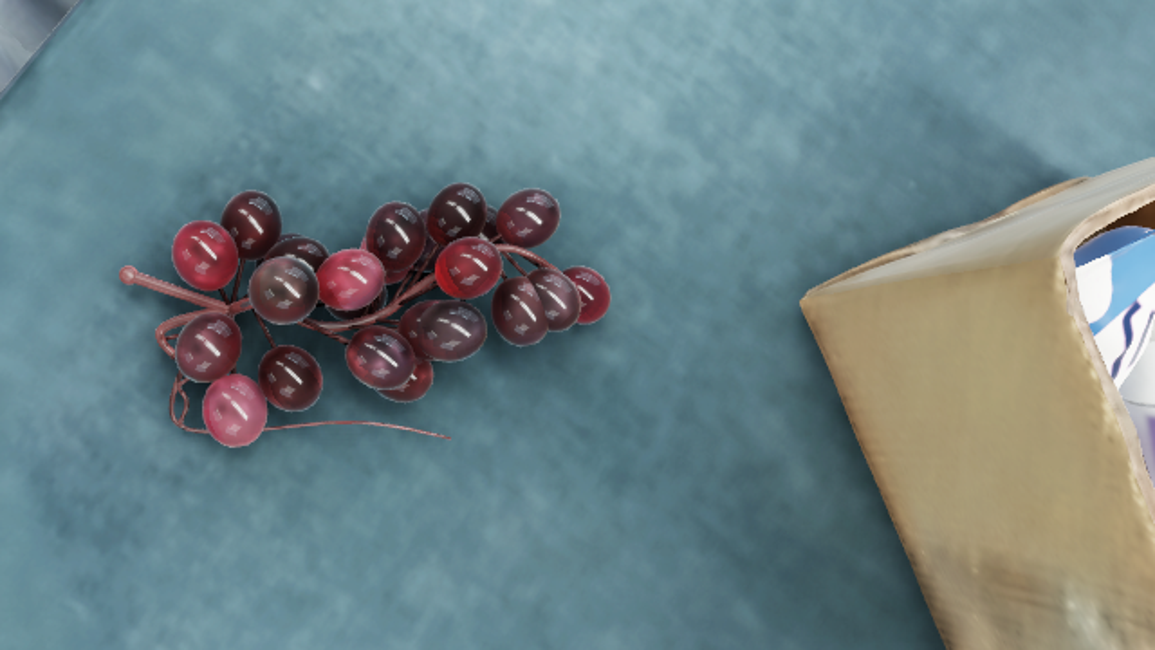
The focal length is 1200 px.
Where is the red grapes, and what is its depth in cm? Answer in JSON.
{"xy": [475, 233], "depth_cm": 38.1}
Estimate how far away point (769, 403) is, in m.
0.433
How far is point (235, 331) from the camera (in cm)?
36.4
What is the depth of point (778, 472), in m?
0.432
